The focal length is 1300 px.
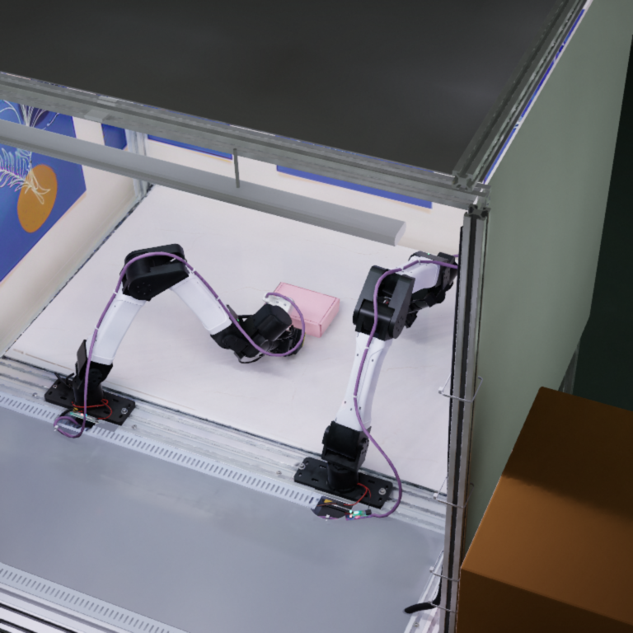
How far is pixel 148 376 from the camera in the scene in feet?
9.75

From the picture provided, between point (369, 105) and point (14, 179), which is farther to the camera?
point (14, 179)

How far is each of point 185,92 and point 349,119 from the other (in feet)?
0.86

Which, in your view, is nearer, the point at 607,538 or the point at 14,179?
the point at 607,538

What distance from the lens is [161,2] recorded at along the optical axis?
2.21 metres

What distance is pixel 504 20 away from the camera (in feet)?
7.00

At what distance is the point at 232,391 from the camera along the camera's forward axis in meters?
2.93

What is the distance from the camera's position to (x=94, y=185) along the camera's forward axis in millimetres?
3316

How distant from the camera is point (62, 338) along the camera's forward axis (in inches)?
121.05

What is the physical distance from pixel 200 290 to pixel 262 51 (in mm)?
761

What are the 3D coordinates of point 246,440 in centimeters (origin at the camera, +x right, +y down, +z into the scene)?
(-15.1, 26.8, 281.8)

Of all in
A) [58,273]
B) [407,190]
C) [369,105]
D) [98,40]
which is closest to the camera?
[407,190]

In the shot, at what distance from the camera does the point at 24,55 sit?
209.3 cm

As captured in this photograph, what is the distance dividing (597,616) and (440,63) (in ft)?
2.85

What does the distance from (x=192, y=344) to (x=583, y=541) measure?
133.0 centimetres

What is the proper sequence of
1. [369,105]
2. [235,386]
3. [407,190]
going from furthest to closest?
[235,386] → [369,105] → [407,190]

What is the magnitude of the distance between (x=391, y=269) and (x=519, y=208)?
21.94 inches

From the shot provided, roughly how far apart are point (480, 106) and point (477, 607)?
74.9 centimetres

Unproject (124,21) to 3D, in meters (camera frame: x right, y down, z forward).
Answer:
(-0.318, -0.490, 2.165)

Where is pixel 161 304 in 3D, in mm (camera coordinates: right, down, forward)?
(-374, -29, 3154)

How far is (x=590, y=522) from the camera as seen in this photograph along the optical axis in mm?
1969

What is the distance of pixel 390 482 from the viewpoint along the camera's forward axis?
8.869 ft
